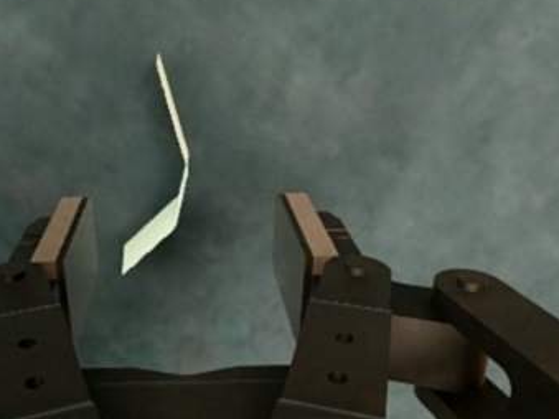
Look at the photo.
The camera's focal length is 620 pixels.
Prompt: How far away from the viewer does pixel [442, 413] sit? Tell me briefly.
Response: Estimated at 4.5 in.

Prompt: Let me know whether pixel [470, 383] is farther from the camera than 10 in.
Response: no

Prompt: Which one is farther, camera-wise: pixel [450, 108] or pixel [383, 332]? Answer in a sentence.
Response: The farther one is pixel [450, 108].

Prompt: How far from the camera would you say the strip at [132, 254] is? Tell me briefly.
Response: Close to 7.9 in.

